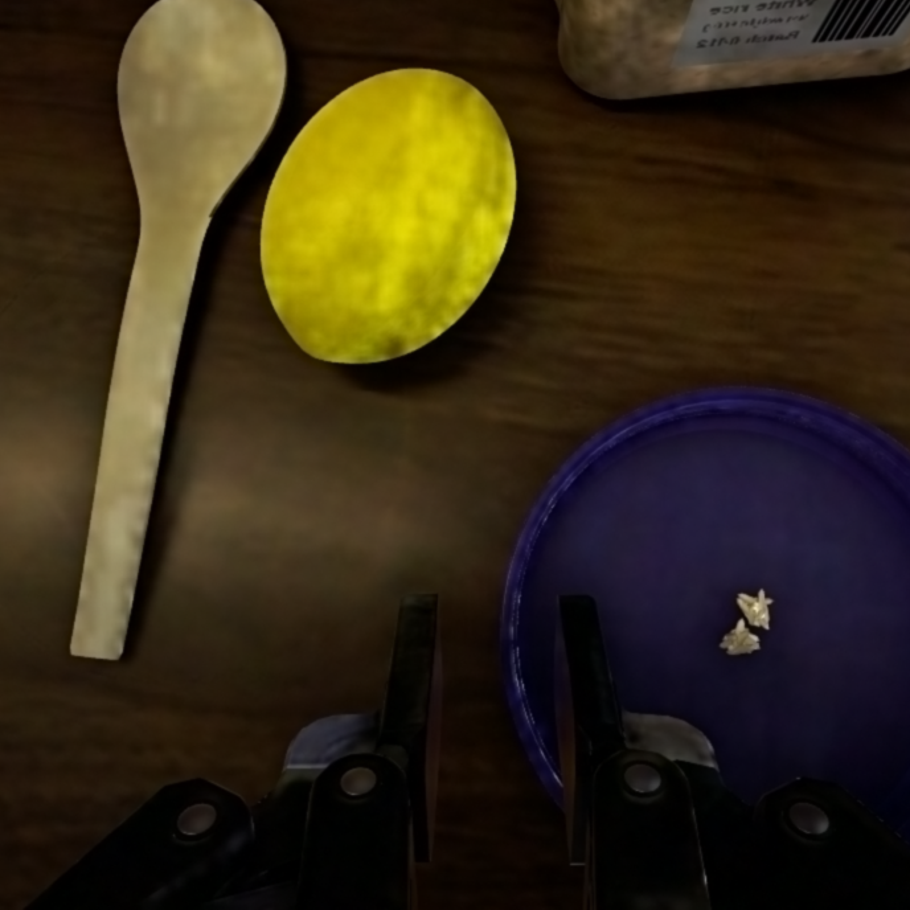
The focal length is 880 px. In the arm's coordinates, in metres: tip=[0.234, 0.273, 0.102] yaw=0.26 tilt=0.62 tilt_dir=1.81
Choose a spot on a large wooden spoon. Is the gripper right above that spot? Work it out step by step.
Large wooden spoon: pixel (230, 98)
Going straight down, the gripper lands at: (496, 633)
Error right in the picture: about -0.060 m
Error up in the picture: about 0.120 m
Picture right, in the arm's axes = (cos(yaw), sin(yaw)) = (cos(0.26), sin(0.26)) = (0.966, 0.257)
Picture up, in the arm's axes = (-sin(yaw), cos(yaw)) = (-0.257, 0.966)
Move = error right * picture right + error up * picture up = -0.060 * (0.966, 0.257) + 0.120 * (-0.257, 0.966) = (-0.089, 0.100) m
New position = tip + move = (0.234, 0.273) + (-0.089, 0.100) = (0.145, 0.373) m
Distance to move = sqrt((-0.089)^2 + 0.100^2) = 0.134 m
Lined up (within 0.02 m)? 0.134 >= 0.02, so no
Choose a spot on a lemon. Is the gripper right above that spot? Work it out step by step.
Lemon: pixel (423, 160)
Going straight down, the gripper lands at: (496, 633)
Error right in the picture: about -0.013 m
Error up in the picture: about 0.081 m
Picture right, in the arm's axes = (cos(yaw), sin(yaw)) = (cos(0.26), sin(0.26)) = (0.966, 0.257)
Picture up, in the arm's axes = (-sin(yaw), cos(yaw)) = (-0.257, 0.966)
Move = error right * picture right + error up * picture up = -0.013 * (0.966, 0.257) + 0.081 * (-0.257, 0.966) = (-0.033, 0.075) m
New position = tip + move = (0.234, 0.273) + (-0.033, 0.075) = (0.201, 0.348) m
Distance to move = sqrt((-0.033)^2 + 0.075^2) = 0.082 m
Lined up (within 0.02 m)? 0.082 >= 0.02, so no
